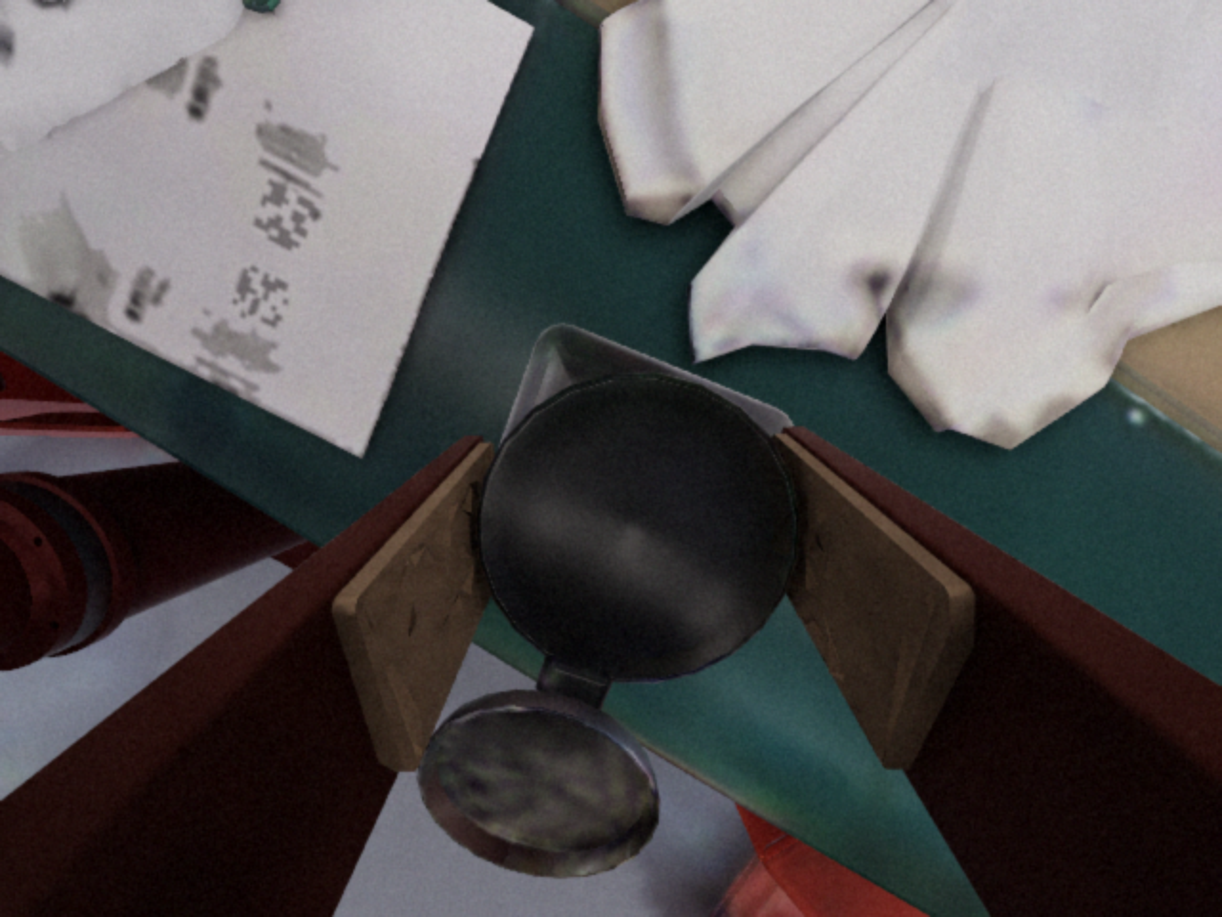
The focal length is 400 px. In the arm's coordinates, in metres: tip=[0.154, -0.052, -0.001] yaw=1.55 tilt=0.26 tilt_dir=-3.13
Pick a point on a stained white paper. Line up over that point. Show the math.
Stained white paper: at (230, 178)
Going straight down, the gripper lands at: (631, 484)
Error right in the image ≈ -0.167 m
Error up in the image ≈ 0.118 m
Image right, in the arm's axes = (cos(yaw), sin(yaw)) = (cos(1.55), sin(1.55)) = (0.021, 1.000)
Image up, in the arm's axes = (-sin(yaw), cos(yaw)) = (-1.000, 0.021)
Move = error right × image right + error up × image up = -0.167 × (0.021, 1.000) + 0.118 × (-1.000, 0.021) = (-0.122, -0.165) m
Target = tip + move = (0.154, -0.052) + (-0.122, -0.165) = (0.032, -0.217) m
Distance to move = √((-0.122)² + (-0.165)²) = 0.205 m
Lined up to begin with (within 0.02 m)? 0.205 ≥ 0.02, so no
